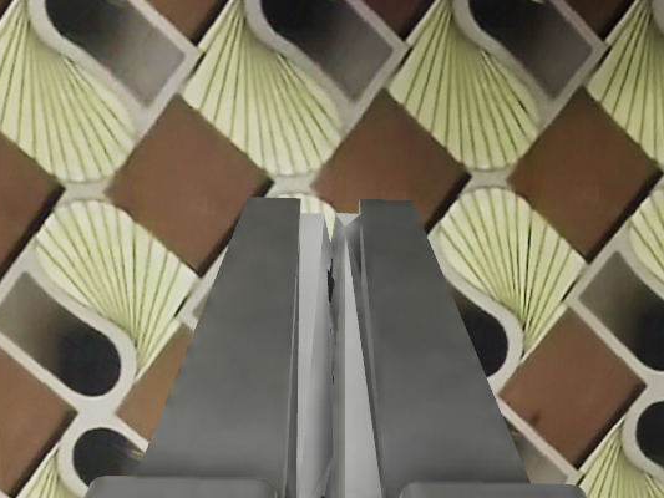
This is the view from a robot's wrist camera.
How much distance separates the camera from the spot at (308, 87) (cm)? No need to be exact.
About 101 cm.
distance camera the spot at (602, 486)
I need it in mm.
Around 1148 mm.
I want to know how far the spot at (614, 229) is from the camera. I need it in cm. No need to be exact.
108 cm, roughly.
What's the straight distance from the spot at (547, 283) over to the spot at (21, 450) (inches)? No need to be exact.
It's about 27 in.
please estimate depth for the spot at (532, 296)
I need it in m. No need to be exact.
Close to 1.09 m.
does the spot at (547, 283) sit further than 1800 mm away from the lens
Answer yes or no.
No
